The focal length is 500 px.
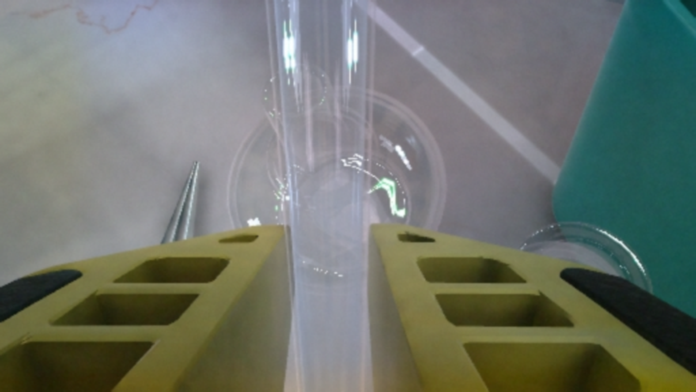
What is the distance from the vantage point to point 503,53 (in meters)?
0.254

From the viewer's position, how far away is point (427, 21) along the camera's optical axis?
10.65 inches

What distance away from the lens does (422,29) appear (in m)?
0.269

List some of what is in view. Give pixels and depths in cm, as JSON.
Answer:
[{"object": "pliers", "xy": [184, 207], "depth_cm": 23.3}, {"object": "clear test tube", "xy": [328, 97], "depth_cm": 6.1}]

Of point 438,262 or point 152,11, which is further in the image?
point 152,11

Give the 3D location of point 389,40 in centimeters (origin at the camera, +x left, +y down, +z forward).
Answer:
(-2.2, -8.4, 26.9)

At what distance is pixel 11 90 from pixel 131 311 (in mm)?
315

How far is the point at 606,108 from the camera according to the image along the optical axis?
0.139 m

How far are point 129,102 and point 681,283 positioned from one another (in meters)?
0.268

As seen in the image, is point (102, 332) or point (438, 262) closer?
point (102, 332)

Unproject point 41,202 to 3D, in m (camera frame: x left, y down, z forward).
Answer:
(0.160, 0.003, 0.262)

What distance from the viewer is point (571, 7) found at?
0.259 metres

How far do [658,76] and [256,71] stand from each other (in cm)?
20.6

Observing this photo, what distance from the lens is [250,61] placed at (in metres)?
0.279

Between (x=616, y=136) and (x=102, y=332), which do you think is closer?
(x=102, y=332)

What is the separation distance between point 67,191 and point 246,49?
0.400 feet

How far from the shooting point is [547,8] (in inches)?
10.28

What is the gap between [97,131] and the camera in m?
0.276
